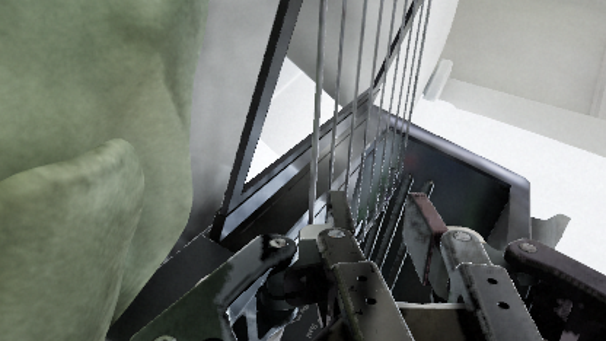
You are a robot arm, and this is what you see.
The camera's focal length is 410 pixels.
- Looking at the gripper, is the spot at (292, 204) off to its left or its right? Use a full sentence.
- To bring the tool in line with the spot at (292, 204), nudge it left.
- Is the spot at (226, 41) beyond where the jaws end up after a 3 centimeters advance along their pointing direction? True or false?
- true
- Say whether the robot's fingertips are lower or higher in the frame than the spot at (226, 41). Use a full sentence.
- The robot's fingertips are lower in the frame.
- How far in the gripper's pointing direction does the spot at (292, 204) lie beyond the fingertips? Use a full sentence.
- The along-axis distance from the fingertips to the spot at (292, 204) works out to 7.9 centimeters.
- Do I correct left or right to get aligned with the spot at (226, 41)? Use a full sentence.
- Aligning the TCP with the spot at (226, 41) requires a shift to the left.
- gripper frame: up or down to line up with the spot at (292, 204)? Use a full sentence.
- For pointing at the spot at (292, 204), the required vertical shift in gripper coordinates is down.
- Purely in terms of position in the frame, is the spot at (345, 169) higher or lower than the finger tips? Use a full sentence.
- The spot at (345, 169) is higher in the frame.
